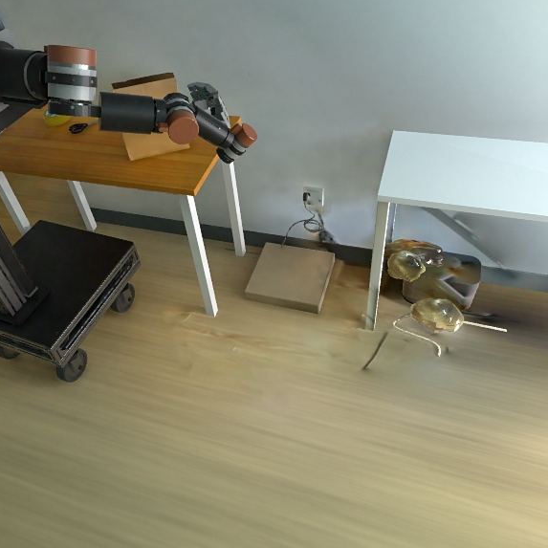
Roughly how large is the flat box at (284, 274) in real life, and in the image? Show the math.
Physical size ≈ 34.7 cm
Edges: (254, 269), (327, 283)
Size in pixels = √((327 - 254)² + (283 - 269)²) = 74 px
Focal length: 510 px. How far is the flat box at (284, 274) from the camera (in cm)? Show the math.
Distance = focal length · physical size / size in pixels = 510 · 34.7 / 74 = 239.1 cm
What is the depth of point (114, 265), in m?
2.05
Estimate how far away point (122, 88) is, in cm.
175.7
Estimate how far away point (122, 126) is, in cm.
139.4
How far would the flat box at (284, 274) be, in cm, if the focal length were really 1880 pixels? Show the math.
Distance = focal length · physical size / size in pixels = 1880 · 34.7 / 74 = 881.6 cm
